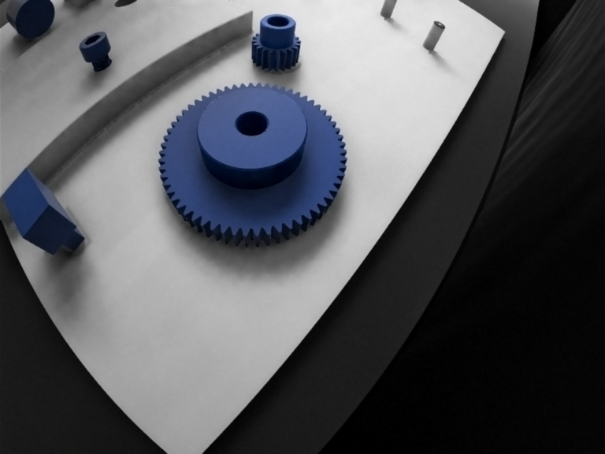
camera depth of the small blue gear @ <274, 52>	11.2 centimeters.
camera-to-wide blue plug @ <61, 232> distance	6.8 centimeters.
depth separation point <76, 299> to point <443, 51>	7.8 centimeters.
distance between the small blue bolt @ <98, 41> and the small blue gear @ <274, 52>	7.6 centimeters.
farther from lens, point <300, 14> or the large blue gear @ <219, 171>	Point <300, 14>.
